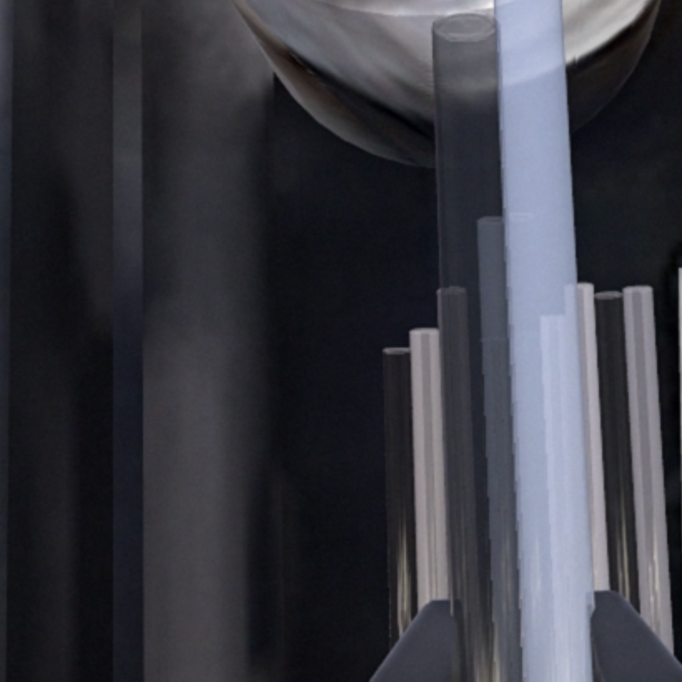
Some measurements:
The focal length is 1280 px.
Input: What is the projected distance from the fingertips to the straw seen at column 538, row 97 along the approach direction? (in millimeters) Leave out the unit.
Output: 17
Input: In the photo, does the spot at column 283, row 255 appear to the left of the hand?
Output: Yes.
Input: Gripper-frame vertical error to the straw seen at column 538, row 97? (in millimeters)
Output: 46 up
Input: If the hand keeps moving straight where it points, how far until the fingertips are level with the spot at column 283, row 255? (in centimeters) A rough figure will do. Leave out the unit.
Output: 16
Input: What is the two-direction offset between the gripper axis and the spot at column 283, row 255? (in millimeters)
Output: 47 left, 32 down
